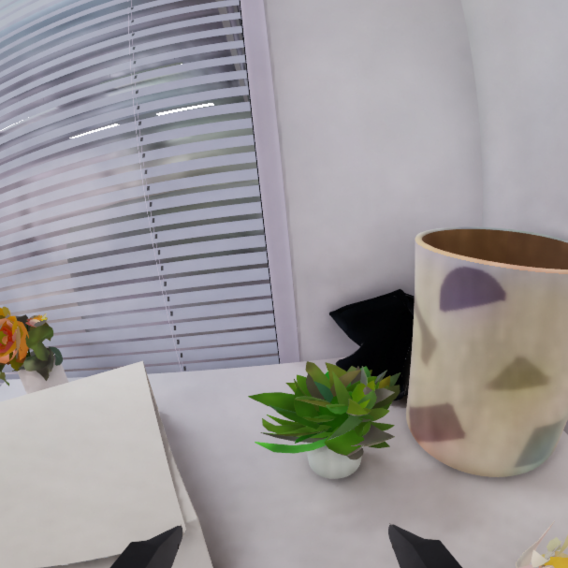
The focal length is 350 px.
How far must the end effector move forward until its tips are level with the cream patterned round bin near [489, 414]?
Roughly 2.9 inches.
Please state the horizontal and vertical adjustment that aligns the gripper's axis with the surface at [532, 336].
6.7 inches to the right and 3.7 inches up.
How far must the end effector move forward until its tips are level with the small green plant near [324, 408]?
Roughly 4.4 inches.
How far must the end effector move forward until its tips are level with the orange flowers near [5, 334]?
Roughly 7.8 inches.
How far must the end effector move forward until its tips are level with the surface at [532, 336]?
Roughly 1.3 inches.
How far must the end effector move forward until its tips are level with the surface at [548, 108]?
Roughly 2.1 inches.
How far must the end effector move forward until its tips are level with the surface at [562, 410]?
Roughly 2.4 inches.
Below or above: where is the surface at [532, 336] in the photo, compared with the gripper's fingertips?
Above.
